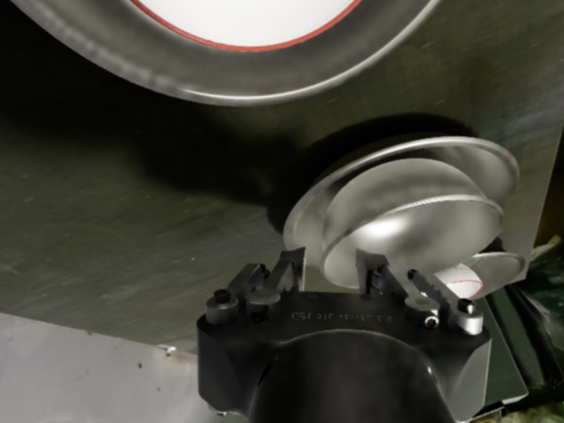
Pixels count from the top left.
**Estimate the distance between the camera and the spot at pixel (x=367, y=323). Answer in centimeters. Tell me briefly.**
Maybe 11.9 centimeters.

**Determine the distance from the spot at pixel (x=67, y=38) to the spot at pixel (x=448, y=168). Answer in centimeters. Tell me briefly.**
Around 19.9 centimeters.

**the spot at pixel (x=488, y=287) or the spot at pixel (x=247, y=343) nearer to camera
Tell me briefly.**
The spot at pixel (x=247, y=343) is closest.

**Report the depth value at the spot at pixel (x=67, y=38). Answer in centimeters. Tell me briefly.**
About 13.0 centimeters.

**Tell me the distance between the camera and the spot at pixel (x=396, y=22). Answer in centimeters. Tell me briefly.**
Around 14.1 centimeters.

